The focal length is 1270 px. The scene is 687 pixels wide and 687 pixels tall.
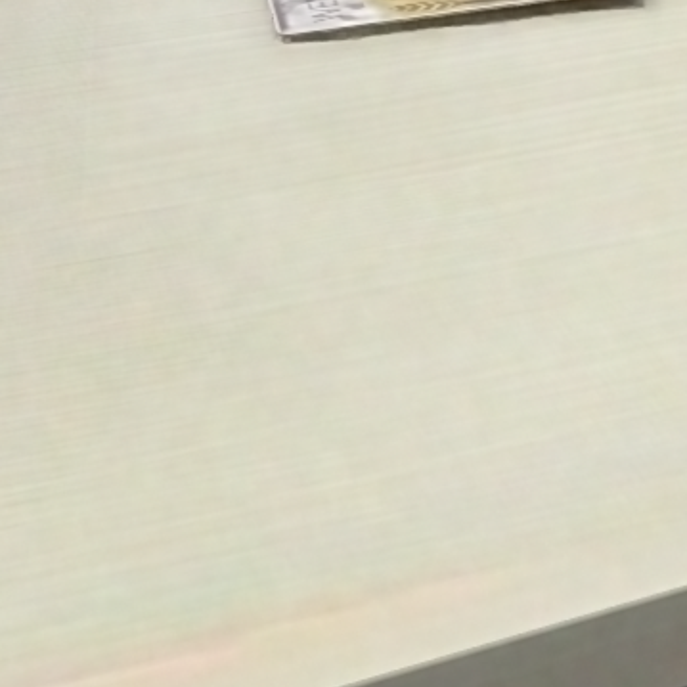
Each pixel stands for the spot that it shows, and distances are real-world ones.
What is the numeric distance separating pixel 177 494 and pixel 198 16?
0.166m

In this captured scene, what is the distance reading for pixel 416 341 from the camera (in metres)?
0.176

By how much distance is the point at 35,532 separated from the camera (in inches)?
5.97

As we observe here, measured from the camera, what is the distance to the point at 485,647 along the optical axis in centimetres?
13.1

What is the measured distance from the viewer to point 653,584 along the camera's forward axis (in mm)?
135

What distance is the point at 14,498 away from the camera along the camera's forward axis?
0.515ft

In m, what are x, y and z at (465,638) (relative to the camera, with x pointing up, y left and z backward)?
(-0.030, -0.013, -0.132)

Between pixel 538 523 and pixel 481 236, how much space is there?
0.215 feet

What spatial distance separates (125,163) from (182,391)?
7.2cm

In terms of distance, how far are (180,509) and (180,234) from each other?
6.6cm

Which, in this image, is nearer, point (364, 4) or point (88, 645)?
point (88, 645)

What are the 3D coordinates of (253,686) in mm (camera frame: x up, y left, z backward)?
(-33, 8, -130)

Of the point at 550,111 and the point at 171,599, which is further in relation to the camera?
the point at 550,111

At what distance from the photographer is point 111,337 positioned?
0.184 m

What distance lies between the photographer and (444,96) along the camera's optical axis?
244 millimetres

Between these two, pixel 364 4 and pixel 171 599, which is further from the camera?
pixel 364 4

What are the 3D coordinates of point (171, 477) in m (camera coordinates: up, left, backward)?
(-0.016, 0.020, -0.157)

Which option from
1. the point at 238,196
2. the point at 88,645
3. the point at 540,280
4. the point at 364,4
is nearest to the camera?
the point at 88,645

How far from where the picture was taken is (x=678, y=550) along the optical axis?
139 millimetres

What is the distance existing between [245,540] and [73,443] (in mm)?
30

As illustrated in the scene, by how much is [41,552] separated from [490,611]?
2.00 inches

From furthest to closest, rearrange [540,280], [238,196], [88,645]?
[238,196] > [540,280] > [88,645]

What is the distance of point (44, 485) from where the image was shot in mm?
158
